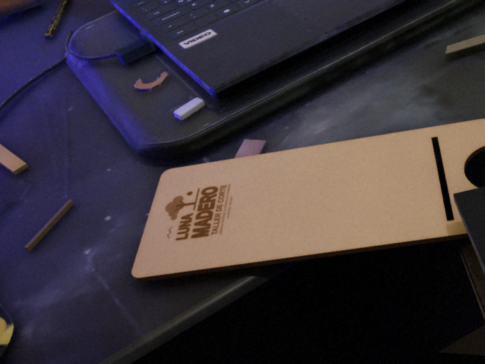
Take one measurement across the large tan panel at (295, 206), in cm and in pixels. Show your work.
Actual span ≈ 17.5 cm
Endpoints: (143, 231), (467, 179)
Span in pixels = √((467 − 143)² + (231 − 179)²) = 328 px
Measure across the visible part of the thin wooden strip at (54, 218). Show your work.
Actual span ≈ 4.2 cm
Endpoints: (26, 250), (71, 200)
Span in pixels = √((71 − 26)² + (250 − 200)²) = 67 px
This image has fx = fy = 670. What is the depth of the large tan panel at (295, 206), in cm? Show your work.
Depth = focal length × actual span ÷ span in pixels = 670 × 17.5 ÷ 328 = 35.7 cm
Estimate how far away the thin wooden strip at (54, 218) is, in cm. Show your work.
Depth = focal length × actual span ÷ span in pixels = 670 × 4.2 ÷ 67 = 42.0 cm
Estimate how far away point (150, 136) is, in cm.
43.3
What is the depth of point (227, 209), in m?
0.366
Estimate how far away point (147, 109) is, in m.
0.461
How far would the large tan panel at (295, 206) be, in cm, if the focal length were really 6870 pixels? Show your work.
Depth = focal length × actual span ÷ span in pixels = 6870 × 17.5 ÷ 328 = 366.5 cm
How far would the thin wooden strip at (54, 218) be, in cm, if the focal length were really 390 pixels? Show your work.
Depth = focal length × actual span ÷ span in pixels = 390 × 4.2 ÷ 67 = 24.4 cm
